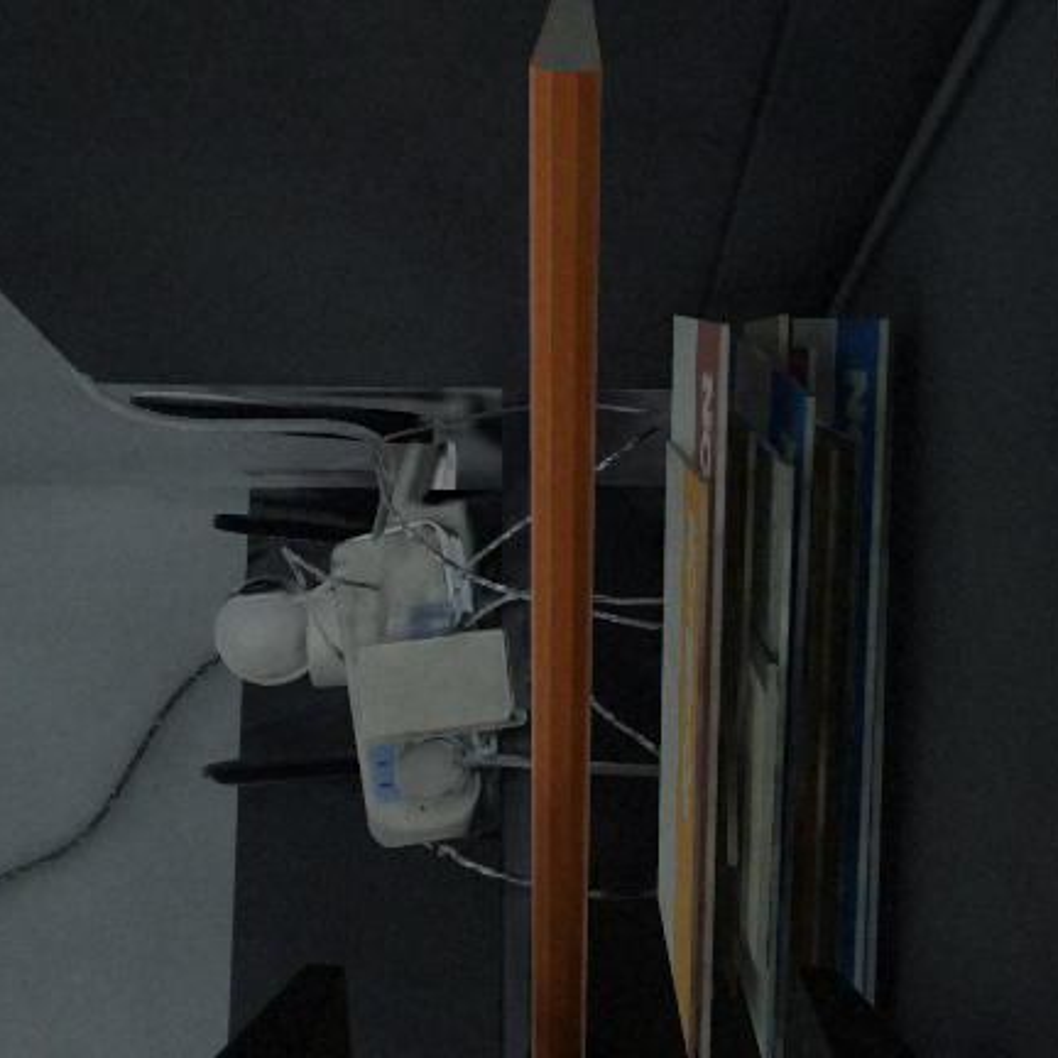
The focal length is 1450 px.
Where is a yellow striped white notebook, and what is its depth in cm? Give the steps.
Location: (682, 611)
Edge pixels: (675, 986), (688, 458)
Size in pixels = √((688 − 675)² + (986 − 458)²) = 528 px
Real size ≈ 19.6 cm
Distance = focal length × real size / size in pixels = 1450 × 19.6 / 528 = 53.8 cm
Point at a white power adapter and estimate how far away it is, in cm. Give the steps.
Location: (466, 677)
Edge pixels: (434, 637), (447, 734)
Size in pixels = √((447 − 434)² + (734 − 637)²) = 98 px
Real size ≈ 5.2 cm
Distance = focal length × real size / size in pixels = 1450 × 5.2 / 98 = 76.9 cm
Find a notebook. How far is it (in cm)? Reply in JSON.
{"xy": [826, 530], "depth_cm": 47.4}
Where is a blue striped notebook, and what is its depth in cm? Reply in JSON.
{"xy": [860, 407], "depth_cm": 49.0}
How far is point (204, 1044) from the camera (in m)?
1.096
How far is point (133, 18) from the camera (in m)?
0.415
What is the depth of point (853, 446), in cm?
48.5
